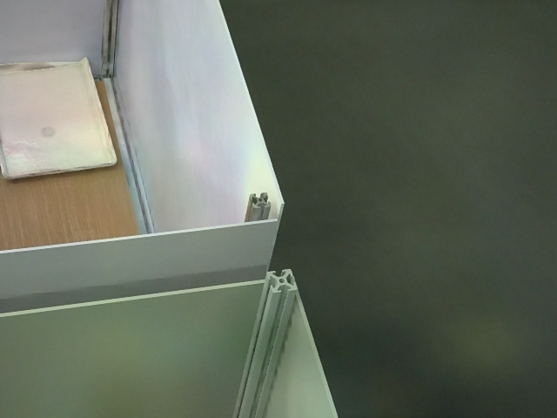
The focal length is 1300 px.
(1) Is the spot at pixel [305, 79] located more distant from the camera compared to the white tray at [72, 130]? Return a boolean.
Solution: True
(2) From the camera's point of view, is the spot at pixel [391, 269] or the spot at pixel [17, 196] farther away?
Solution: The spot at pixel [391, 269].
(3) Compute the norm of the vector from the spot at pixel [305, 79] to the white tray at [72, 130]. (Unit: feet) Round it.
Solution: Approximately 5 feet.
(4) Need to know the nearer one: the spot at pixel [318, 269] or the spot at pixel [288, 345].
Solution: The spot at pixel [288, 345].
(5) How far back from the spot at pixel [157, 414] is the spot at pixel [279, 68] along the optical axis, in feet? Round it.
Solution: Approximately 8 feet.
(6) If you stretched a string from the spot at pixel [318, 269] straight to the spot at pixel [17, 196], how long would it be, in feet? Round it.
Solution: Approximately 4 feet.
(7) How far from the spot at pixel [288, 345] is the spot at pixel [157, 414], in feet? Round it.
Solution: Approximately 1 foot.
